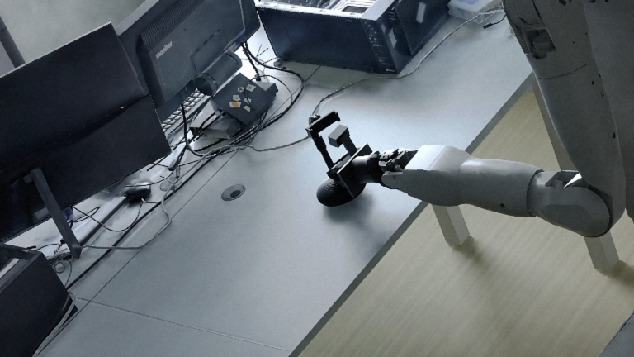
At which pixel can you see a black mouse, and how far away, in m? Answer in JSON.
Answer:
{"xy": [135, 193], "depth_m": 4.009}

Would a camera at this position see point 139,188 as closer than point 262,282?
No

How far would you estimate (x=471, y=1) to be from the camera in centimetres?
413.8

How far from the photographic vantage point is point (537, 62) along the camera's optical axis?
10.313ft

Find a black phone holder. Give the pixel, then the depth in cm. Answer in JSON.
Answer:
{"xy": [319, 124], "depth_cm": 355.2}

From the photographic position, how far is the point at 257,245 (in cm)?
369.1

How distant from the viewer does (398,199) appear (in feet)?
11.946

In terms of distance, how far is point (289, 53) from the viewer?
427.6 centimetres

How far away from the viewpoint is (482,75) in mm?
3922

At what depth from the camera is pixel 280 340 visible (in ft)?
11.125

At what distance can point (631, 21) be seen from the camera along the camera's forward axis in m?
3.218

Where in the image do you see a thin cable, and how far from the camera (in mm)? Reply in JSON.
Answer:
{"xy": [248, 142], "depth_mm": 4038}

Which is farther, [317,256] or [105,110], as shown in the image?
[105,110]

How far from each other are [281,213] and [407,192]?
0.378 m

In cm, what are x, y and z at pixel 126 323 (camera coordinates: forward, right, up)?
(362.7, -40.0, -30.4)

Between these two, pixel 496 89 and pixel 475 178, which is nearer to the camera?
pixel 475 178

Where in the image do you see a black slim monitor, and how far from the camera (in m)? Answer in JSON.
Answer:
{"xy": [73, 117], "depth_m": 3.868}

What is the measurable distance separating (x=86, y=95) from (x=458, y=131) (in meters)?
0.833

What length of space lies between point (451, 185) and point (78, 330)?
87.4 cm

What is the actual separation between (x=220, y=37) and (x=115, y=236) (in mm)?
547

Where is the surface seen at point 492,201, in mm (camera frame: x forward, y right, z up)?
(3359, 341, -44)
